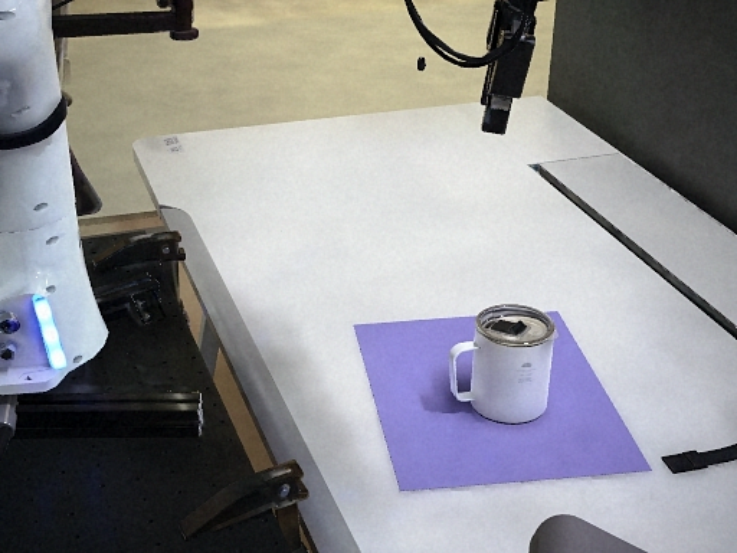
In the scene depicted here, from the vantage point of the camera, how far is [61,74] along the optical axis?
249.4 centimetres

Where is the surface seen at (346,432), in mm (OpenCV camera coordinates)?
(-24, 166, 1256)

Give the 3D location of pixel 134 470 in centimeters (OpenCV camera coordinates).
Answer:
(-20.5, 17.0, 103.4)

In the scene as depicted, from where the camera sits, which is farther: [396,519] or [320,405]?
[320,405]

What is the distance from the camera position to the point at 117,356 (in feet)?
3.94

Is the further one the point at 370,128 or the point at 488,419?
the point at 370,128

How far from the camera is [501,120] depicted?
3.407ft

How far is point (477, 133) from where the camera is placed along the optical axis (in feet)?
6.71

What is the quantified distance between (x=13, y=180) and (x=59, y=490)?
0.27 meters

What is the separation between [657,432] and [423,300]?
371mm

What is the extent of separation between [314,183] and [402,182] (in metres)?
0.14

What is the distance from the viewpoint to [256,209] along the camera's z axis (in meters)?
1.75

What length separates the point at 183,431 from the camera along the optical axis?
107.5 cm

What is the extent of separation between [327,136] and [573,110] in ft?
1.52

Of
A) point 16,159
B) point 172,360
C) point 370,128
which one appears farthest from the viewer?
point 370,128

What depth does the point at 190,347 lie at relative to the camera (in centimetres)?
121.7

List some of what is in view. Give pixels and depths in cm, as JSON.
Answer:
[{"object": "white mug", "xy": [504, 379], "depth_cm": 124.3}, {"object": "purple mat", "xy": [428, 406], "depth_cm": 129.7}]

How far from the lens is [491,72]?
3.327ft
